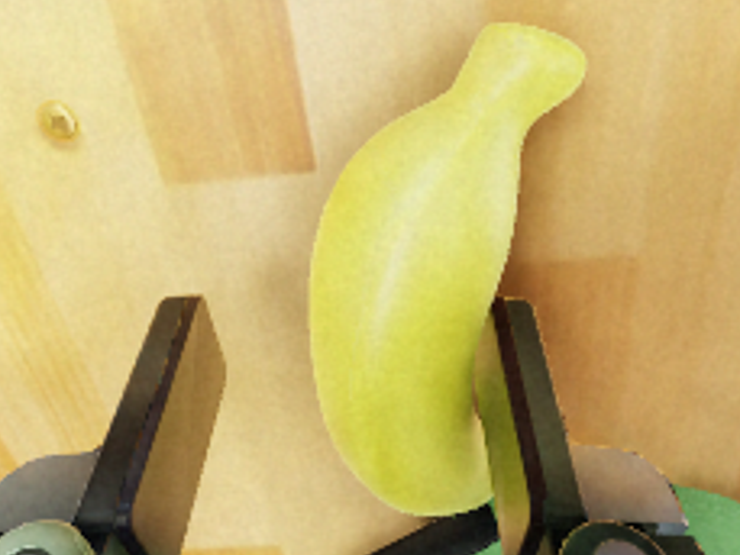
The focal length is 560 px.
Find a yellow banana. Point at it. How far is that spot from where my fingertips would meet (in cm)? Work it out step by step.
Where the fingertips would meet: at (348, 328), depth ≈ 10.2 cm
Yellow banana: at (421, 240), depth ≈ 7.5 cm
Ahead = object depth - fingertip depth = 7.5 - 10.2 = -2.7 cm
Right of the fingertips ≈ 1.1 cm
Down from the fingertips ≈ -1.5 cm
Straight-line distance = √(ahead² + right² + down²) = √((-2.7)² + 1.1² + (-1.5)²) = 3.3 cm
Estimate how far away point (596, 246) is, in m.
0.110
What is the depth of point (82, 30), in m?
0.093
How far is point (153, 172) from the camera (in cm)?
10.5
